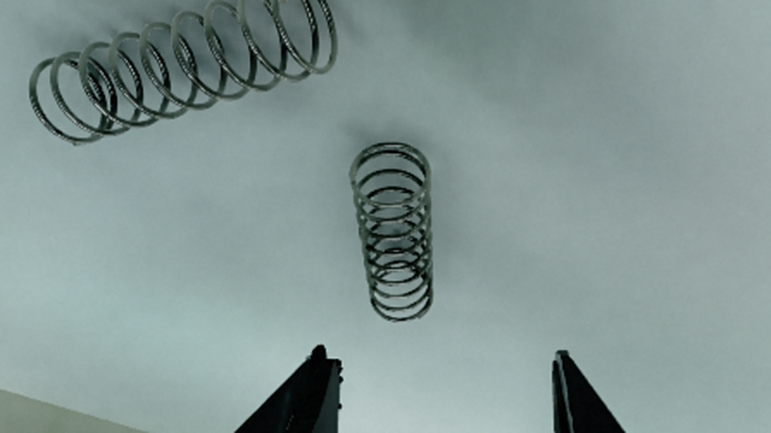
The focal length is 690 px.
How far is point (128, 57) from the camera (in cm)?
12.2
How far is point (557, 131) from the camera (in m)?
0.14
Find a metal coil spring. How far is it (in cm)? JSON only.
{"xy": [401, 204], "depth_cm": 12.9}
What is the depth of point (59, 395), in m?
0.25
